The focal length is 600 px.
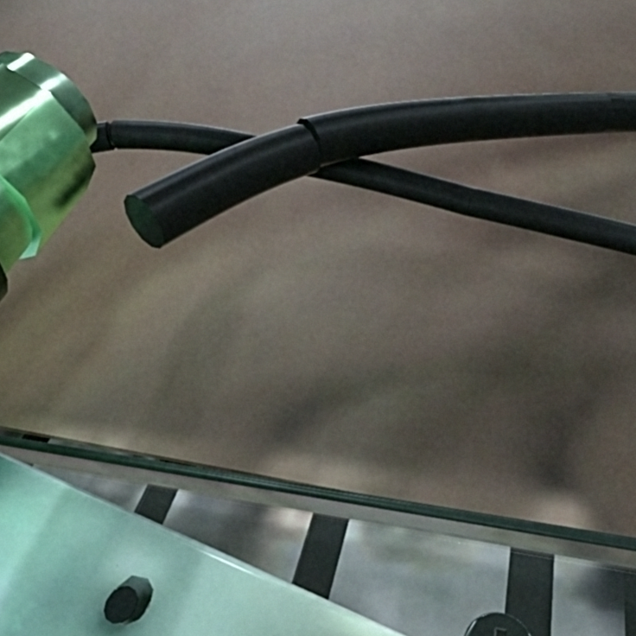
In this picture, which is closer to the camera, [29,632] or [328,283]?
[29,632]

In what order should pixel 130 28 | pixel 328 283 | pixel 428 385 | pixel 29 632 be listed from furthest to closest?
pixel 130 28, pixel 328 283, pixel 428 385, pixel 29 632

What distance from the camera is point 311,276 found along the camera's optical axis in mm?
167

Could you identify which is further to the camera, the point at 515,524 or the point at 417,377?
the point at 417,377

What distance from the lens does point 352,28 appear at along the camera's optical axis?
26.2 cm

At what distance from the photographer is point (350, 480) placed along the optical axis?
12.6 cm

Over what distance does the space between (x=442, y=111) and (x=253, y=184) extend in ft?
0.148

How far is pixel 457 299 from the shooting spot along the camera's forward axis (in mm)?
149

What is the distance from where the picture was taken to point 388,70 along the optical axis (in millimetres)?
231

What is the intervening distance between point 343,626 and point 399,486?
0.167 ft

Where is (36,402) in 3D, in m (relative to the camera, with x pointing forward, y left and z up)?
(0.161, 0.071, -0.021)

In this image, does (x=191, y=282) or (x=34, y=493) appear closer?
(x=34, y=493)

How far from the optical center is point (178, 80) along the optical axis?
0.867 ft

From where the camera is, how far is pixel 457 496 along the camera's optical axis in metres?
0.118

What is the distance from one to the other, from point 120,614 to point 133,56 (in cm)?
27.5

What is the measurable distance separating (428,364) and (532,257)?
0.043 meters

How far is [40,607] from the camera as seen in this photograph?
84 millimetres

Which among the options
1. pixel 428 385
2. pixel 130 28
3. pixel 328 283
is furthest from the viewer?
pixel 130 28

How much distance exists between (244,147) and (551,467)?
85 mm

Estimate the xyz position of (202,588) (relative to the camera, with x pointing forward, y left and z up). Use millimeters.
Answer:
(81, 14, -35)

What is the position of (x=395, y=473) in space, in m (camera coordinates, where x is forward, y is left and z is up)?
(0.124, -0.016, -0.032)

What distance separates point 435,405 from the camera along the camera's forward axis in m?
0.132
